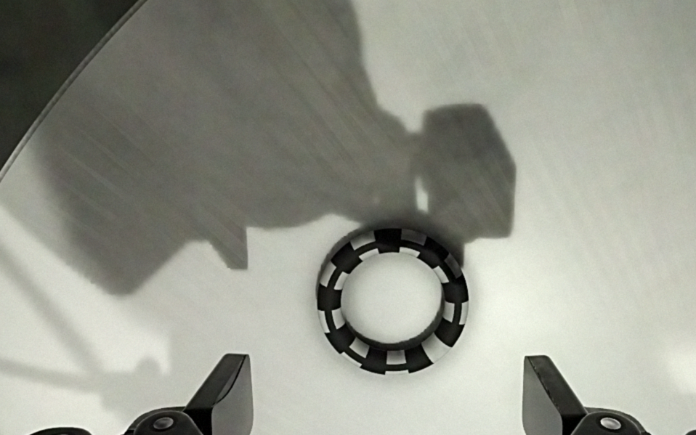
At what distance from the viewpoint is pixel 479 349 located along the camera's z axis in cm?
24.1

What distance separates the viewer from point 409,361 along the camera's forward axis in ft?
0.767

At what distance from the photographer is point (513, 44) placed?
21.9cm

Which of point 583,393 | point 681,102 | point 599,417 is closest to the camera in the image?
point 599,417

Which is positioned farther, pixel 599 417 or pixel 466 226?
pixel 466 226

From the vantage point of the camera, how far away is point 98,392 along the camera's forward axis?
0.839ft

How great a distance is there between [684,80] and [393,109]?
0.371 feet

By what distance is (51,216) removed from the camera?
0.243m

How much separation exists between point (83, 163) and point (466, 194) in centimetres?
15.2

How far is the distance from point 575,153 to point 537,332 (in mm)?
75

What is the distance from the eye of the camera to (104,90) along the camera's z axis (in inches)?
9.17

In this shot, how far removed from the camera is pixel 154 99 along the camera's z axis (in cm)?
23.2

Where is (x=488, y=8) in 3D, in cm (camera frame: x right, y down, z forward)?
(5.3, -7.9, 21.7)

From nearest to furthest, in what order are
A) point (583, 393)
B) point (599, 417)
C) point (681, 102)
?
point (599, 417) → point (681, 102) → point (583, 393)

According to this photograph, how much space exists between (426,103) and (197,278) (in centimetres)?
11.7

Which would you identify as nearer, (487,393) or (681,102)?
(681,102)

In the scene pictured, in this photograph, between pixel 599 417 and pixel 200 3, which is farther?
pixel 200 3

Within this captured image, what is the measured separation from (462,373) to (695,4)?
0.171 m

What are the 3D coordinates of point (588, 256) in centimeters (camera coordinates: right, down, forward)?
(9.8, 1.6, 23.1)

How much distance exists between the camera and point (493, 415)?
24.6 centimetres

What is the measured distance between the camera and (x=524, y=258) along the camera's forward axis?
23.3cm

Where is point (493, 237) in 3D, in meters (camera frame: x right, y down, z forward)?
(0.059, 0.008, 0.233)

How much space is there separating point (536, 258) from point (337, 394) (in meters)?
0.101
